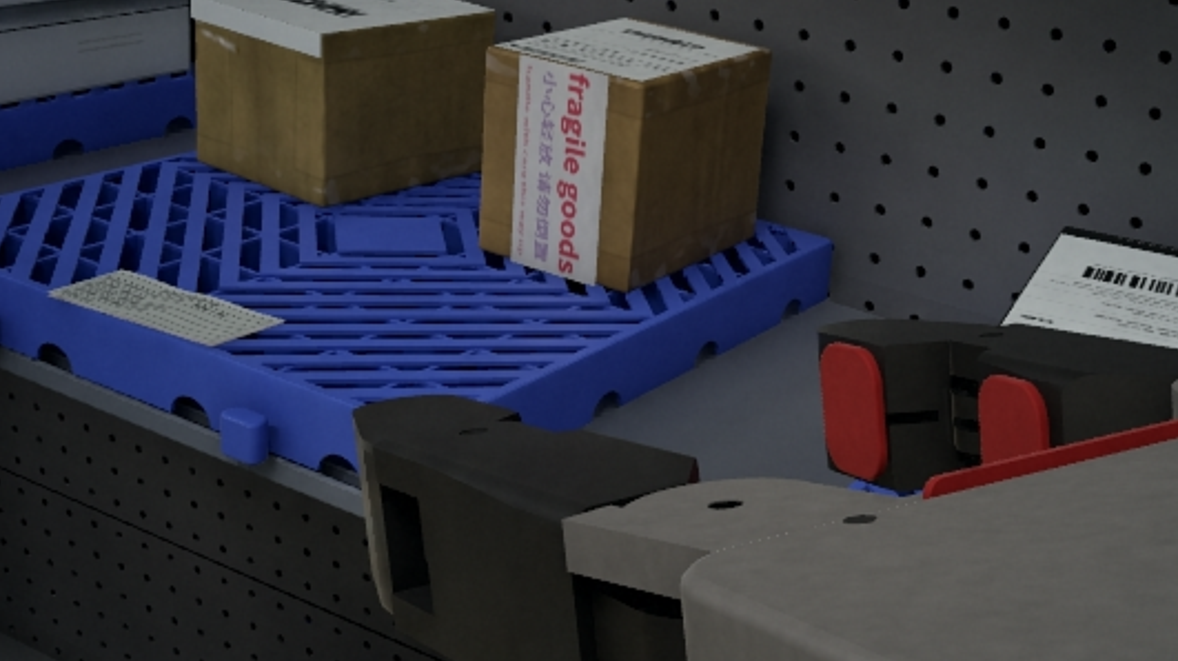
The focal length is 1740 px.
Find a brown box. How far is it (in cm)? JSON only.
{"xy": [622, 167], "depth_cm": 72.4}
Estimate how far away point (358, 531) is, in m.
1.080
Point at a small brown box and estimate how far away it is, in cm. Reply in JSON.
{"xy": [307, 125], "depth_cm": 79.2}
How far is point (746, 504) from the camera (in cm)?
27.8
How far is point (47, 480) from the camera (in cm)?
122.3
